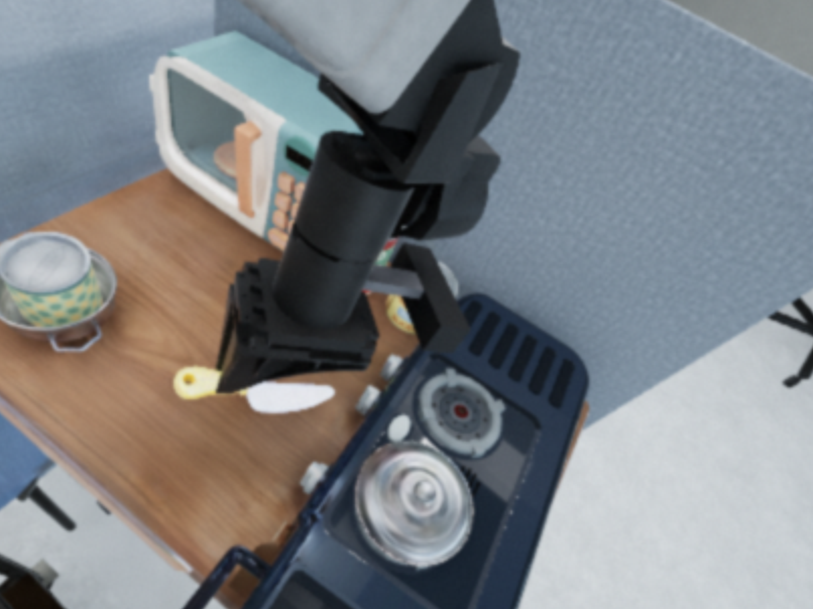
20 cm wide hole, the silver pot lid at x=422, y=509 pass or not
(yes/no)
yes
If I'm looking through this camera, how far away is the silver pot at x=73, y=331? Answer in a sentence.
The camera sees the silver pot at x=73, y=331 at a depth of 38.5 cm.
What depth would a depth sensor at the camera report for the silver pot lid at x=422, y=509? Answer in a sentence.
From where the picture was taken, the silver pot lid at x=422, y=509 is about 32.7 cm away.
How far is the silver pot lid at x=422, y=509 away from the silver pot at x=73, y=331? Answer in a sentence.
Measured point to point, the silver pot lid at x=422, y=509 and the silver pot at x=73, y=331 are 32.6 cm apart.
